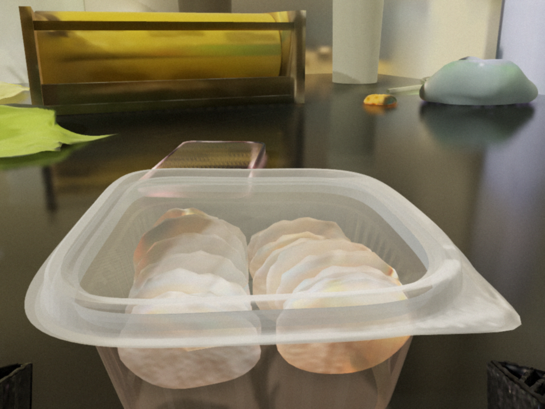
Of the green cloth at pixel (41,124) and the clear container at pixel (343,273), which lies nearer to the camera? the clear container
Guess how far the pale grey cylinder at pixel (364,48) is from the lens. Report lengths in metres. 1.159m
Is it the spot at (21,129) or the wooden dispenser at pixel (158,92) that's closer to the camera? the spot at (21,129)
